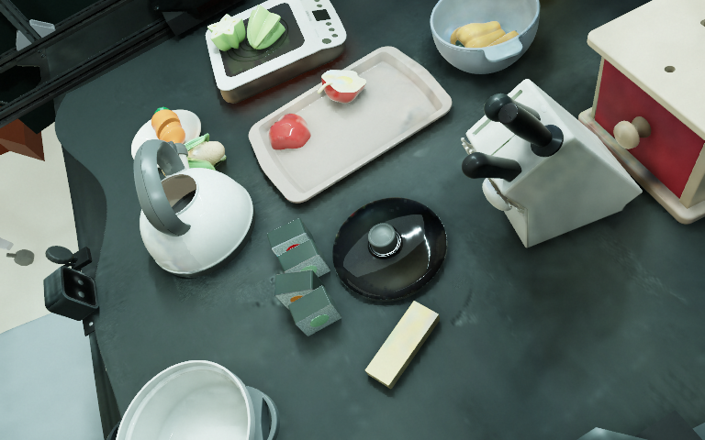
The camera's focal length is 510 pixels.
[request] Camera-to-kettle at (181, 220) range, in millimetres? Just the number.
[reply] 510
[request] What margin of depth does the rectangular tray at (337, 131) have over the pot lid at (372, 238), in millimetres? Just the number.
[reply] 127
[request] Is the gap between the camera and the orange toy vegetable at (160, 122) smaller than 300mm? Write 1 for yes and 0 for no.
[reply] 0
[request] Which is the closer of the two, the spot at pixel (612, 435) or the spot at pixel (432, 71)?
[reply] spot at pixel (612, 435)
[request] How far into the scene is the spot at pixel (238, 31), counting from the camera, in millimetres? Just the number.
[reply] 679
[request] What distance separates the spot at pixel (301, 418) from the camera, in millimetres? Just the number.
[reply] 439
[request] the depth at the spot at pixel (298, 118), in millimetres? Just the number.
[reply] 613
